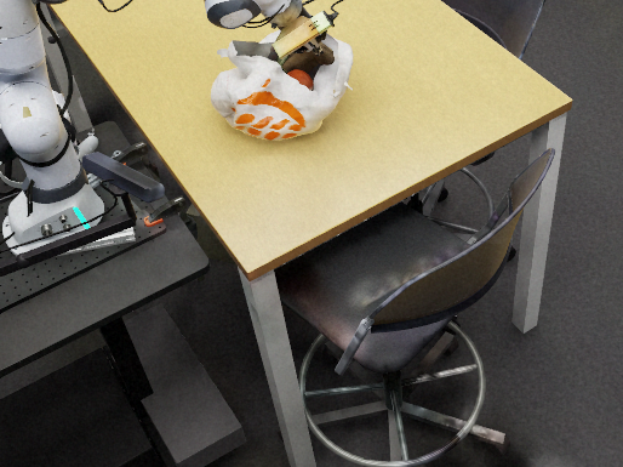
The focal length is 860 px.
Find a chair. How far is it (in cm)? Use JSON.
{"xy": [393, 302], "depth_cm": 167.7}
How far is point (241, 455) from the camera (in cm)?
259.9
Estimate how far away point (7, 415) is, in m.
2.489
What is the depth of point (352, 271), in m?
2.103
